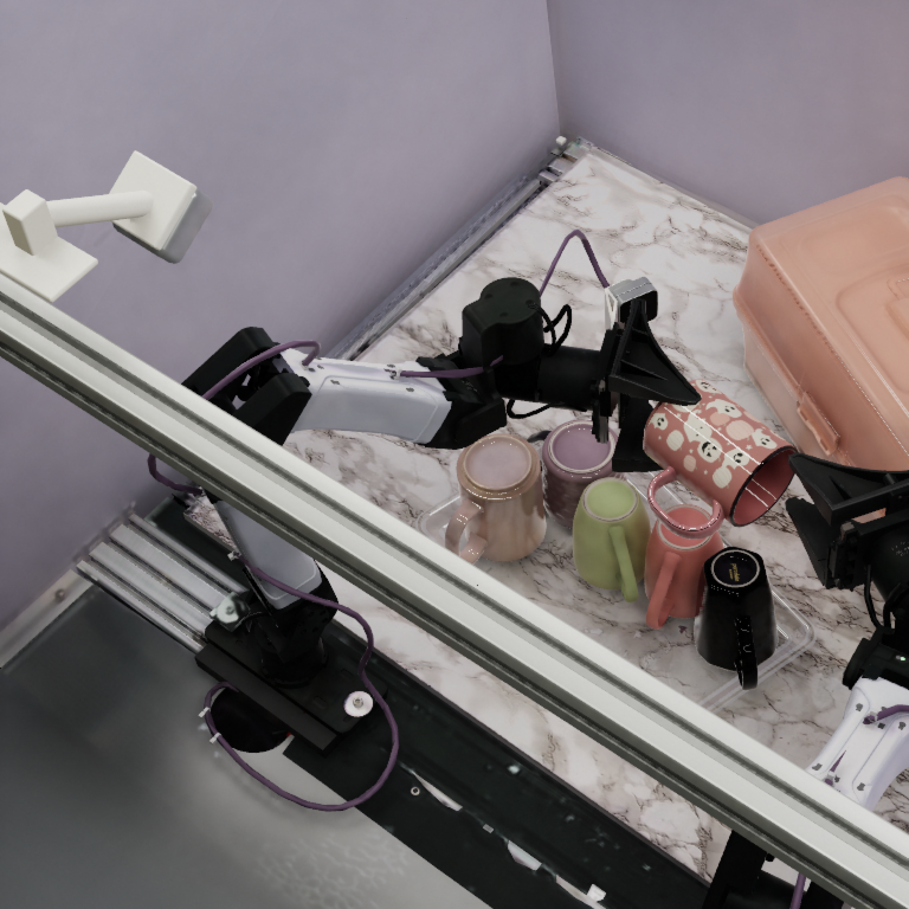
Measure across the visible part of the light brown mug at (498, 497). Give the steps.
True size ≈ 8.5 cm
Opposite edges: (460, 500), (543, 494)
Size in pixels = √((543 - 460)² + (500 - 494)²) = 83 px
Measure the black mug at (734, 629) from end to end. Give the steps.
True size ≈ 13.9 cm
Opposite edges: (725, 548), (742, 689)
Size in pixels = √((742 - 725)² + (689 - 548)²) = 142 px
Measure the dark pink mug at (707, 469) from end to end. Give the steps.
True size ≈ 13.6 cm
Opposite edges: (646, 423), (764, 513)
Size in pixels = √((764 - 646)² + (513 - 423)²) = 148 px
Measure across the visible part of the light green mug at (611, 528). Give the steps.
True size ≈ 12.1 cm
Opposite edges: (602, 588), (619, 478)
Size in pixels = √((619 - 602)² + (588 - 478)²) = 111 px
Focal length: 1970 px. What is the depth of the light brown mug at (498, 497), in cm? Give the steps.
Depth = focal length × true size / size in pixels = 1970 × 8.5 / 83 = 201.7 cm
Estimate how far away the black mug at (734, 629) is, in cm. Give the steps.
Depth = focal length × true size / size in pixels = 1970 × 13.9 / 142 = 192.8 cm
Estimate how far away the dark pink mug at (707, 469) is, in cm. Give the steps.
Depth = focal length × true size / size in pixels = 1970 × 13.6 / 148 = 181.0 cm
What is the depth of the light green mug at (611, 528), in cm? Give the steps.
Depth = focal length × true size / size in pixels = 1970 × 12.1 / 111 = 214.7 cm
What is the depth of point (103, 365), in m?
1.030
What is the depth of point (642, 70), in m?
2.324
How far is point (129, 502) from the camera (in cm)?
215.5
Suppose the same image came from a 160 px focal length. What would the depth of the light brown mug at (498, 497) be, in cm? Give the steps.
Depth = focal length × true size / size in pixels = 160 × 8.5 / 83 = 16.4 cm
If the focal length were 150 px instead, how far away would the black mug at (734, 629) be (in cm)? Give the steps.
Depth = focal length × true size / size in pixels = 150 × 13.9 / 142 = 14.7 cm
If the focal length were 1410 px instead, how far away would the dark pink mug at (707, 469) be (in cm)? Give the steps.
Depth = focal length × true size / size in pixels = 1410 × 13.6 / 148 = 129.6 cm
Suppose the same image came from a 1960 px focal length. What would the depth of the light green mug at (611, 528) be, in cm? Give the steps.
Depth = focal length × true size / size in pixels = 1960 × 12.1 / 111 = 213.7 cm
